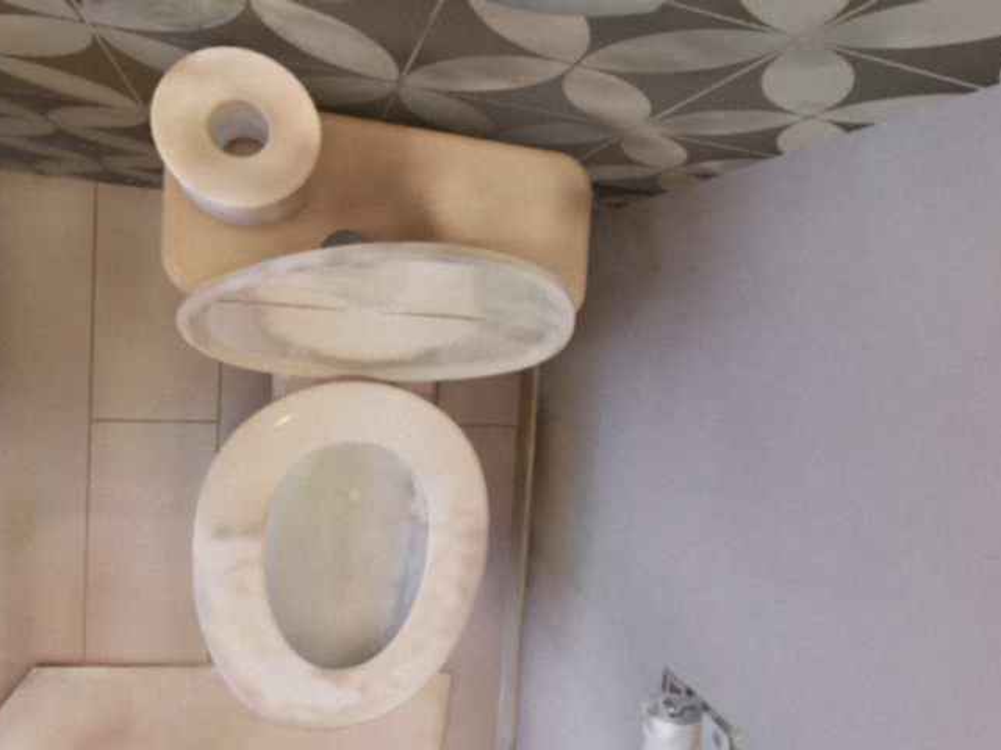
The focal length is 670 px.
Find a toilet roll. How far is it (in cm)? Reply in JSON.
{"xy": [213, 102], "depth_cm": 45.6}
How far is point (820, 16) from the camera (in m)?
0.407
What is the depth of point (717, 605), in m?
0.771
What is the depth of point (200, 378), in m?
1.190
